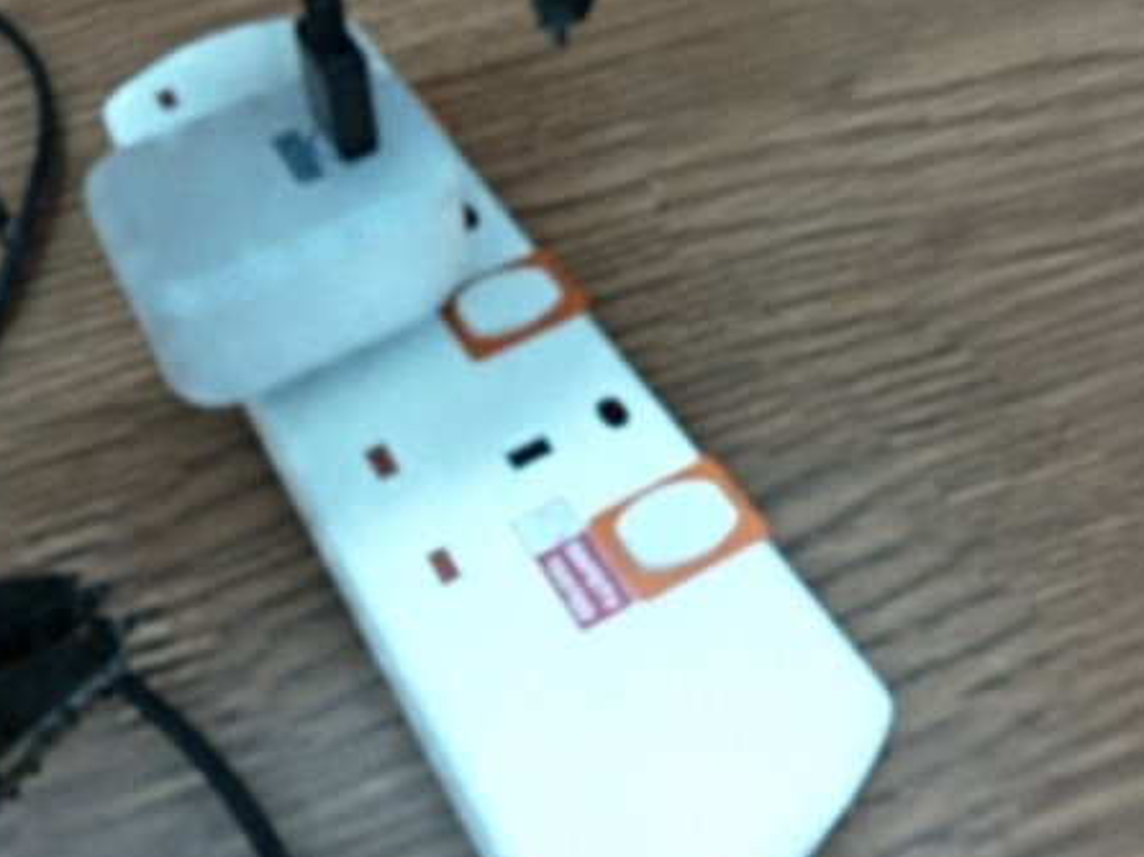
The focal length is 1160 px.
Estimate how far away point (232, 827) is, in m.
0.189
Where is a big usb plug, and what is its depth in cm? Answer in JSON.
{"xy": [352, 106], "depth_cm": 18.2}
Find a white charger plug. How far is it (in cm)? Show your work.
Location: (211, 214)
Edges: (126, 297), (455, 151)
Size in pixels = sqrt((455 - 126)^2 + (297 - 151)^2) = 360 px
True size: about 5.8 cm
Distance from the camera = focal length * true size / size in pixels = 1160 * 5.8 / 360 = 18.7 cm
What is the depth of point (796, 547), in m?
0.214
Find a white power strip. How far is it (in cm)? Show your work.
Location: (429, 450)
Edges: (391, 684), (707, 456)
Size in pixels = sqrt((707 - 391)^2 + (684 - 456)^2) = 390 px
True size: about 6.3 cm
Distance from the camera = focal length * true size / size in pixels = 1160 * 6.3 / 390 = 18.7 cm
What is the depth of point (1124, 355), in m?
0.235
